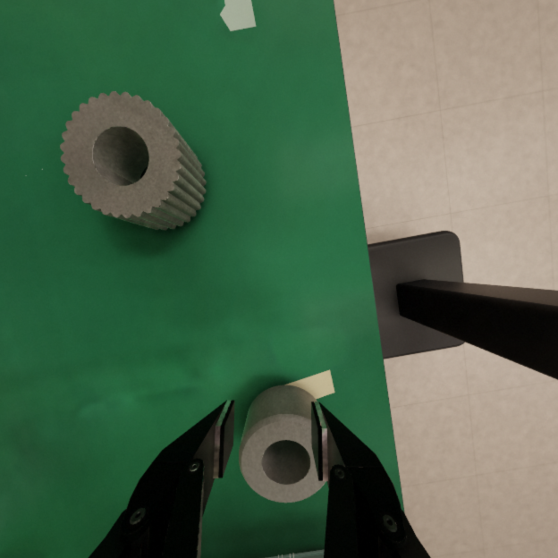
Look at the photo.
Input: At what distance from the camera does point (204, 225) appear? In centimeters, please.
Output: Roughly 20.4 cm.
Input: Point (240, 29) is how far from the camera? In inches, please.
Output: Roughly 7.4 in.
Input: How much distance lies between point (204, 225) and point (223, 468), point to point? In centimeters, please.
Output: Roughly 21.1 cm.
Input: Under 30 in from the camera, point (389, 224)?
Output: No.
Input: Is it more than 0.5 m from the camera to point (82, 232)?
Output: No.
